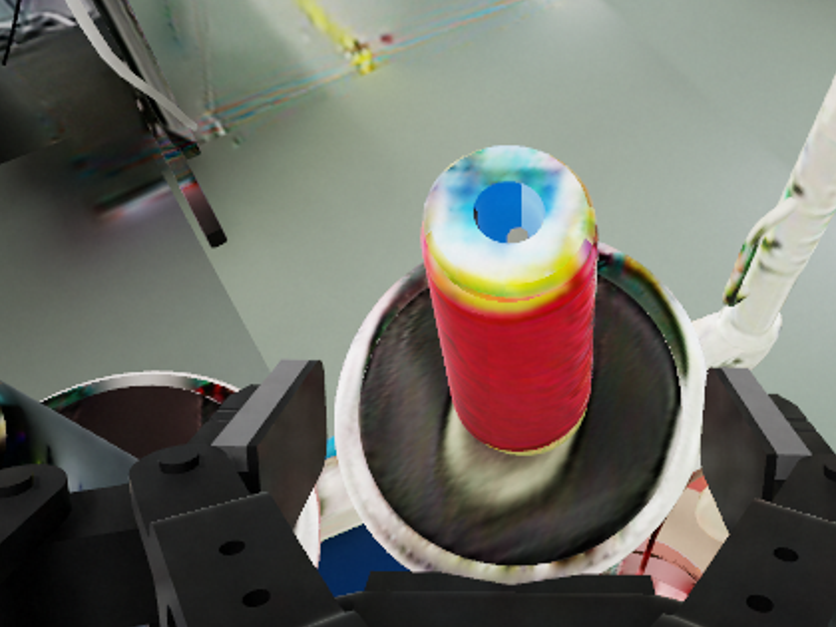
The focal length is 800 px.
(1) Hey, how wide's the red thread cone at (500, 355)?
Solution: 4.1 cm
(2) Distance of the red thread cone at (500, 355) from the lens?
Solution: 19.4 cm
